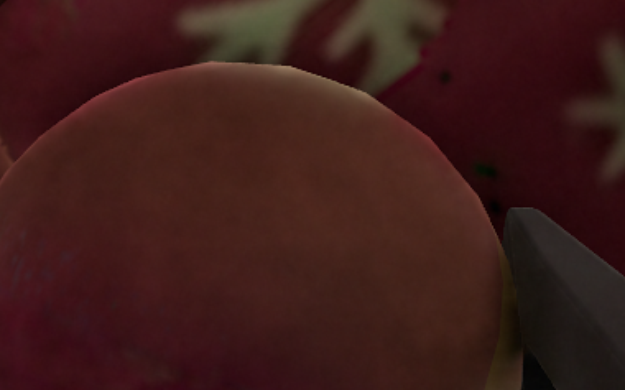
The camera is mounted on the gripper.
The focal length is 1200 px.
Work out how far the spot at pixel [38, 160] is from the camera's viewpoint.
about 10.2 centimeters
Tell me the distance between the camera and the spot at pixel [351, 325].
about 9.1 centimeters
what is distance between the spot at pixel [477, 88] and the spot at pixel [7, 193]
about 5.3 centimeters
Compute the norm of the vector from the spot at pixel [351, 325] to the spot at pixel [314, 325].
about 0.3 centimeters
What's the depth to the spot at pixel [333, 241]?
about 9.2 centimeters
I'd like the distance from the camera to the spot at pixel [314, 325].
about 9.0 centimeters
I'm checking: the spot at pixel [477, 88] further than 30 centimeters from the camera?
no
